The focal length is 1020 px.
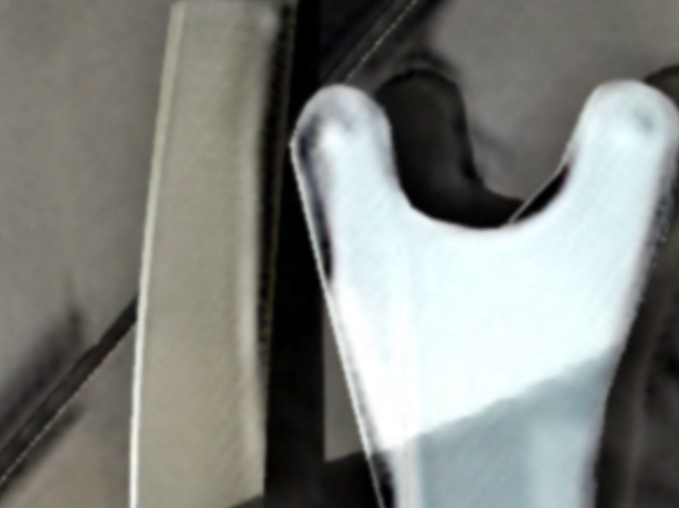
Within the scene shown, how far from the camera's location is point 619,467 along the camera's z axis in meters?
0.121

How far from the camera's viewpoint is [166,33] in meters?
0.123

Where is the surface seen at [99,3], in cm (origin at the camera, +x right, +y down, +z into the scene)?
(-2.9, -3.0, 12.3)

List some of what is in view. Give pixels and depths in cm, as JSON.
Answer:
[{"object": "short flat bar", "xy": [243, 108], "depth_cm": 11.8}]

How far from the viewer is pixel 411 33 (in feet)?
0.412

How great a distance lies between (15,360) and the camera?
0.116 metres

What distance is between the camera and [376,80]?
0.408 feet

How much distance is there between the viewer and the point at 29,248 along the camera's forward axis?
4.63 inches

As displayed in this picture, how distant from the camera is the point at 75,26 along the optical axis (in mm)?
122

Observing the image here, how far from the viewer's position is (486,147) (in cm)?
12.4

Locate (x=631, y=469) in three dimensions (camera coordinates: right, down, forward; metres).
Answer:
(0.033, 0.025, 0.121)
